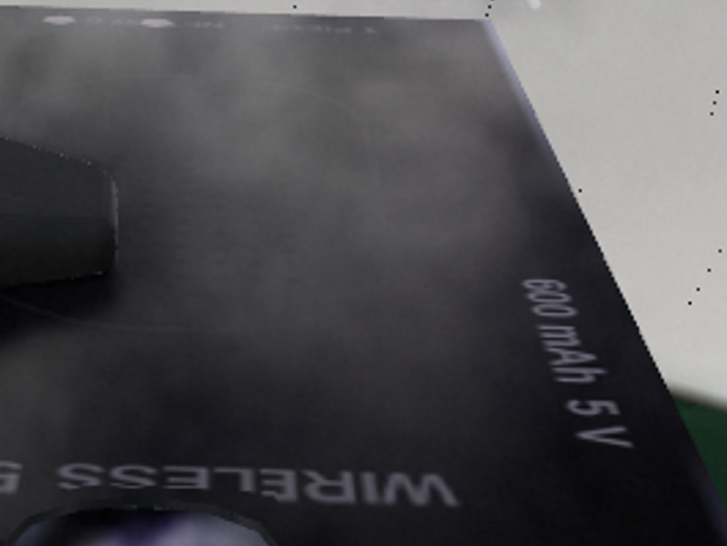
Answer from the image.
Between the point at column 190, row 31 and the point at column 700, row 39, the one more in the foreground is the point at column 190, row 31.
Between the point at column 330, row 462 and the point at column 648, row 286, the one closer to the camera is the point at column 330, row 462.
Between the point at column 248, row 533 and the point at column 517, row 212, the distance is 5.4 centimeters.
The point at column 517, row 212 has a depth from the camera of 16.3 centimeters.
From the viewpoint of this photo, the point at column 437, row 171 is 17.1 centimeters away.
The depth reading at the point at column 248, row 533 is 11.6 centimeters.
